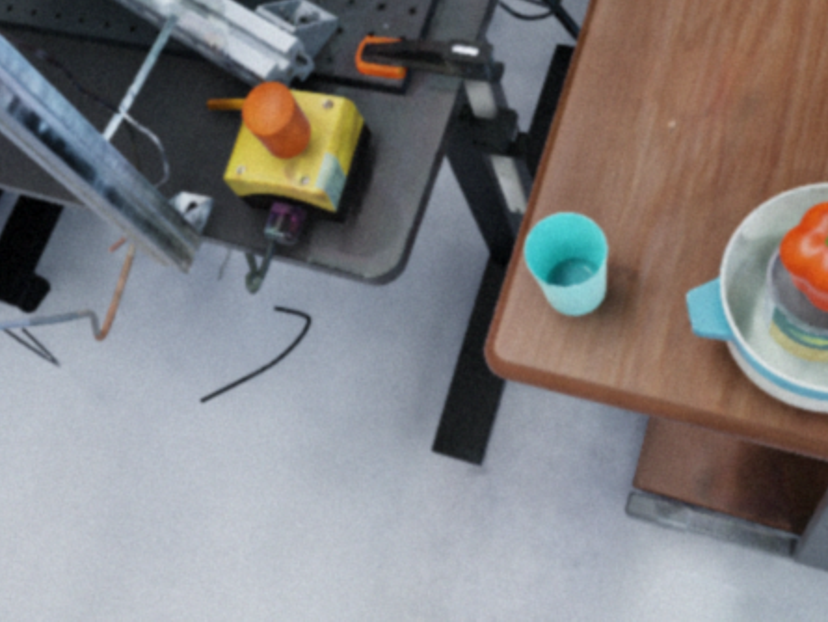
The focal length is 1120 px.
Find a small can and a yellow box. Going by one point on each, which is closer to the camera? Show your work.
Small can: at (782, 330), depth ≈ 64.6 cm
Yellow box: at (315, 142), depth ≈ 76.1 cm
Depths: 64.6 < 76.1
Closer: small can
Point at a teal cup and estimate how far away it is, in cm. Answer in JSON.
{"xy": [555, 263], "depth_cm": 72.7}
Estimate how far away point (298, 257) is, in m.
0.796
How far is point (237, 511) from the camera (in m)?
1.516
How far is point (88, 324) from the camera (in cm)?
168.4
